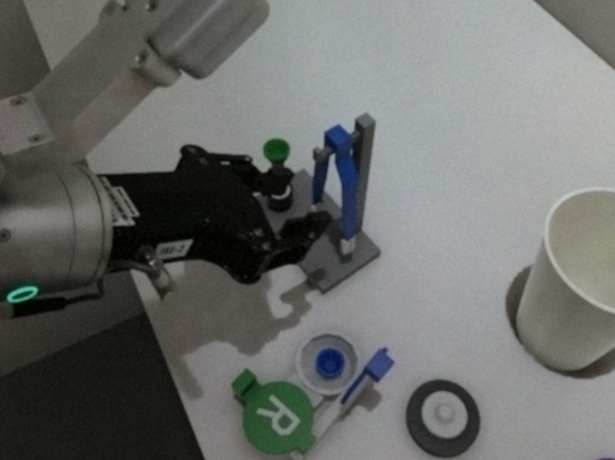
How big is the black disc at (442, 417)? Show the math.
True span ≈ 4.9 cm
Opposite edges: (416, 444), (468, 392)
Span in the image = √((468 − 416)² + (444 − 392)²) = 74 px
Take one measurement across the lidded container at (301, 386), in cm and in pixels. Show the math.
True span ≈ 9.2 cm
Opposite edges: (248, 443), (348, 337)
Span in the image = √((348 − 248)² + (443 − 337)²) = 146 px
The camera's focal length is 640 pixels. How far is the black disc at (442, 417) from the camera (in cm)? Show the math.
Depth = focal length × true span ÷ span in the image = 640 × 4.9 ÷ 74 = 42.4 cm
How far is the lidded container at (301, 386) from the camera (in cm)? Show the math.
Depth = focal length × true span ÷ span in the image = 640 × 9.2 ÷ 146 = 40.3 cm
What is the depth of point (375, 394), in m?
0.428
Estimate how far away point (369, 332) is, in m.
0.456
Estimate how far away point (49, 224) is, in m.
0.260
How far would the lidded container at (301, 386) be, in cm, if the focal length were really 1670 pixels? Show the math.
Depth = focal length × true span ÷ span in the image = 1670 × 9.2 ÷ 146 = 105.2 cm
